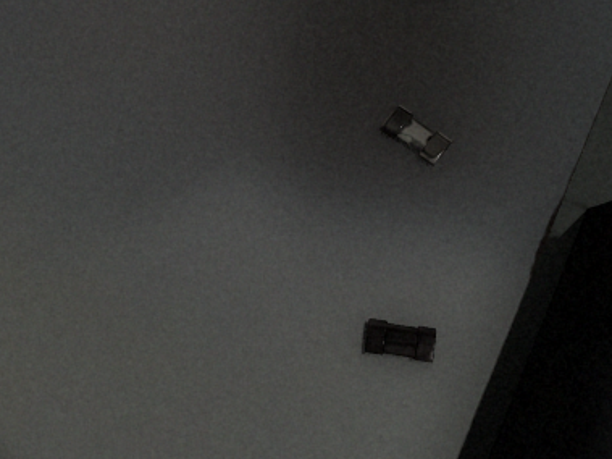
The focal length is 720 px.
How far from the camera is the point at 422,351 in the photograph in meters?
0.199

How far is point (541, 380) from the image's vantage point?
0.689 metres

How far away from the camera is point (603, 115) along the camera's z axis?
105.2cm

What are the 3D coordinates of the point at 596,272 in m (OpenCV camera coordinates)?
(0.300, 0.044, 0.725)

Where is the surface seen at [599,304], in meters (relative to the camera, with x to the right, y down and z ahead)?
(0.299, 0.076, 0.713)

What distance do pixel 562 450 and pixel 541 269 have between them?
0.823 feet

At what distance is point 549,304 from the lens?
2.349 ft

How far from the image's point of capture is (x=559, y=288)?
72.0 cm

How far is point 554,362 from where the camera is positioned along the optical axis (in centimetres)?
69.5

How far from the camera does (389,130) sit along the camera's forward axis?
0.222 meters

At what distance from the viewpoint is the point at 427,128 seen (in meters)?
0.223
